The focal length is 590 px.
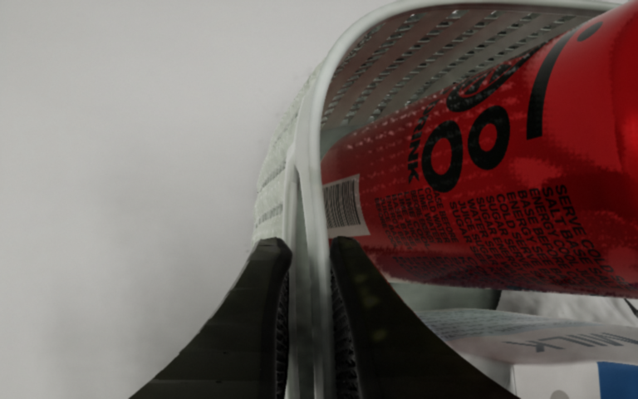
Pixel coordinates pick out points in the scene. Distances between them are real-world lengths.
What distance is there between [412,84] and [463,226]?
0.266 ft

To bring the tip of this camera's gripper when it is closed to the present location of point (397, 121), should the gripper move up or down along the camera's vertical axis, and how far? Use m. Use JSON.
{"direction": "up", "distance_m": 0.037}

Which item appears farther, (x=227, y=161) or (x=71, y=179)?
(x=227, y=161)

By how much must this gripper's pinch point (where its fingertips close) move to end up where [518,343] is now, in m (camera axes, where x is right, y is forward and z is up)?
(0.049, 0.016, -0.018)

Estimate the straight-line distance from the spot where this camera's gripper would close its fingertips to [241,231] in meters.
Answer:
0.138

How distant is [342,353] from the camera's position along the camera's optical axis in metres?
0.097

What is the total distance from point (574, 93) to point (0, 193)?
20.9 centimetres

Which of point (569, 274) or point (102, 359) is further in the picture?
point (102, 359)

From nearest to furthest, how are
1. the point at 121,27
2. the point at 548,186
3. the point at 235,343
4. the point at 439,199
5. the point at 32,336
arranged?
the point at 235,343
the point at 548,186
the point at 439,199
the point at 32,336
the point at 121,27

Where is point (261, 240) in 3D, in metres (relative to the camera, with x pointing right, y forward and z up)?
(-0.011, 0.118, -0.008)

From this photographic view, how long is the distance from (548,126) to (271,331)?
0.192ft

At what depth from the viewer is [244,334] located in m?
0.084

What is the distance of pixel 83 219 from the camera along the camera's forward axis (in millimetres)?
236

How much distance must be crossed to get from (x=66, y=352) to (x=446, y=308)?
14.9 centimetres

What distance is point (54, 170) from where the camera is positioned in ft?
0.768

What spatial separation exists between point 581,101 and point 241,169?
181mm

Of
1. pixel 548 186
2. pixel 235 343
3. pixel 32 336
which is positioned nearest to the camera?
pixel 235 343

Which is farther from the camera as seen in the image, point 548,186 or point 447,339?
point 447,339

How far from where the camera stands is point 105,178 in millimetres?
241

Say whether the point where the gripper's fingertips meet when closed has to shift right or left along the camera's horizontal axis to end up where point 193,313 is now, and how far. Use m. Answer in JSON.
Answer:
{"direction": "left", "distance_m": 0.050}

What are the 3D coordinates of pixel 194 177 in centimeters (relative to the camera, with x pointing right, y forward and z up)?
(-5.3, 25.3, 0.9)

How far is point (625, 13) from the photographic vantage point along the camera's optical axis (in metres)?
0.098

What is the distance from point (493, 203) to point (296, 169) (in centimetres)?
4.2

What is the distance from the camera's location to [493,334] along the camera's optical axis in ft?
0.499

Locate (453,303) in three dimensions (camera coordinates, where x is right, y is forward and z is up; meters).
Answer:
(0.054, 0.236, -0.041)

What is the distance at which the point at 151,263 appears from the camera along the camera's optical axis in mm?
244

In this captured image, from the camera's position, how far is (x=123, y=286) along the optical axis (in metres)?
0.239
